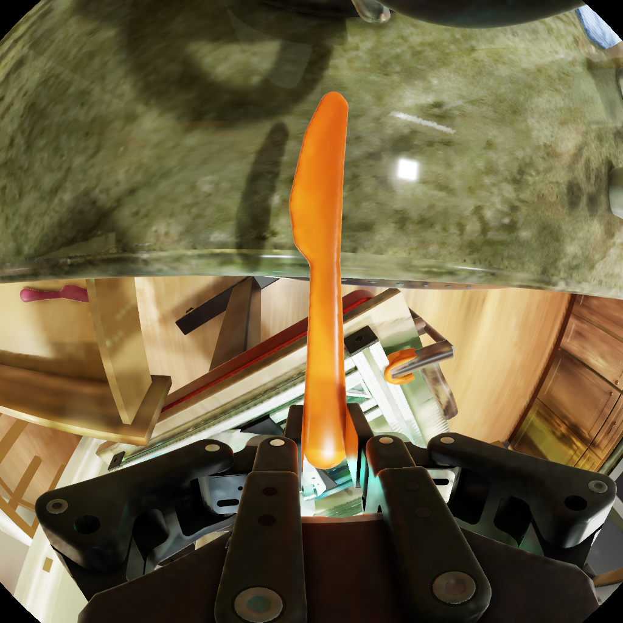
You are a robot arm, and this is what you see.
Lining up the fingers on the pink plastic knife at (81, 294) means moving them 32.2 centimetres left and 7.1 centimetres up.
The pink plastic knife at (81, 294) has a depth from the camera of 30.0 centimetres.
